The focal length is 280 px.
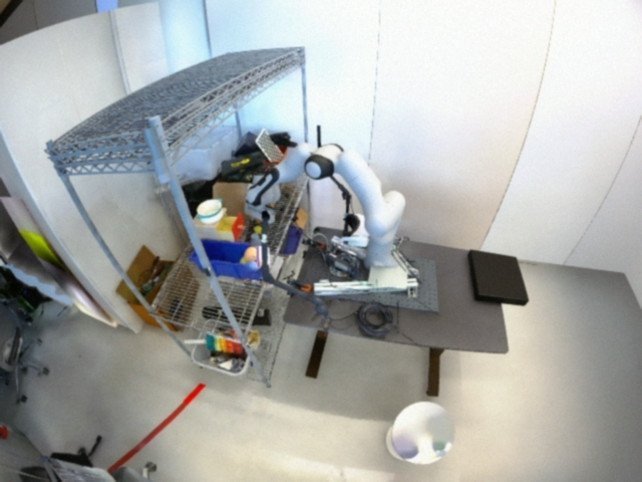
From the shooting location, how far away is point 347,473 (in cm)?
119.9

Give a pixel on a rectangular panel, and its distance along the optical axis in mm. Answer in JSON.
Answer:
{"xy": [264, 141], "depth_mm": 1770}

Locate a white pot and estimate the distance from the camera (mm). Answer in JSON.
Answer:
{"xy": [208, 210], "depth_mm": 1358}

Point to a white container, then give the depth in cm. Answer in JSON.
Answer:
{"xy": [416, 432], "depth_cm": 109.7}

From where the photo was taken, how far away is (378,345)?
1797mm

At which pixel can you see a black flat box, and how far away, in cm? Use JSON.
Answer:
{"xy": [498, 281], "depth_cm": 118.1}

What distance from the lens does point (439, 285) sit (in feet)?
4.08

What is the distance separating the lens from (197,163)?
69.06 inches

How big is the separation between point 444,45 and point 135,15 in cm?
200.5

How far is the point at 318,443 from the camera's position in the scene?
4.392 ft

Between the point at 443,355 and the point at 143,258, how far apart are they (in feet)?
7.47

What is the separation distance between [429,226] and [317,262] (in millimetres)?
1342

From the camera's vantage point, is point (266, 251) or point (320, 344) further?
point (320, 344)

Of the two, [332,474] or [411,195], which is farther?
[411,195]

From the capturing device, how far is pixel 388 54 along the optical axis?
1418 mm

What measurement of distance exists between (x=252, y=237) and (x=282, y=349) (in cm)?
83.3

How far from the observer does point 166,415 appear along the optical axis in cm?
139.6

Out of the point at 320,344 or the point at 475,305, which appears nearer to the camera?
the point at 475,305

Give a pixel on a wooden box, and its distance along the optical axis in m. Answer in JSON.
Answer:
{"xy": [230, 229], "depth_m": 1.402}

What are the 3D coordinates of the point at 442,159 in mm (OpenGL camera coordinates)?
(873, 585, -1832)

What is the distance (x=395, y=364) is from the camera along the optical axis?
1694 millimetres

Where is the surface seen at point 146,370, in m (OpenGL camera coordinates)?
(-1.253, -0.928, -1.612)
